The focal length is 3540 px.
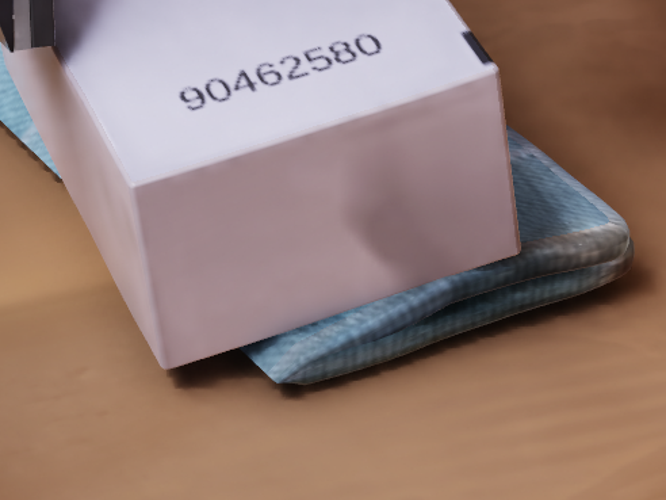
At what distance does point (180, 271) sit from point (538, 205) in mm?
63

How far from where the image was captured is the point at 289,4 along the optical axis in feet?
1.699

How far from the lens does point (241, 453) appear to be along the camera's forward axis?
497mm

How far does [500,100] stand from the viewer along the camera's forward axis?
500mm

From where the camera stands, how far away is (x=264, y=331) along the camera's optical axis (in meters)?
0.508

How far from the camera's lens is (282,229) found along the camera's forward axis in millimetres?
499

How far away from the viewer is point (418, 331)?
1.692ft

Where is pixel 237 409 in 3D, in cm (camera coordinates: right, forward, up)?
(-1.4, 50.6, -2.3)

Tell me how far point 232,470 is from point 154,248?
3.3 centimetres

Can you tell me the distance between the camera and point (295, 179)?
0.495m

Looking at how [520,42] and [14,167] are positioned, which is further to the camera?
[520,42]

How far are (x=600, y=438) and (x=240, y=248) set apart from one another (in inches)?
2.28

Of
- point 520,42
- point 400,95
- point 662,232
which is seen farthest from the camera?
point 520,42

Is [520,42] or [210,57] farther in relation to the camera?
[520,42]

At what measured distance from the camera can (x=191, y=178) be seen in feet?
1.603

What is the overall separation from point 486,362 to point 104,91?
0.069 meters

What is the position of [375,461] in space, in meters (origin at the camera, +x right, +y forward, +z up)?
(0.006, 0.496, -0.030)
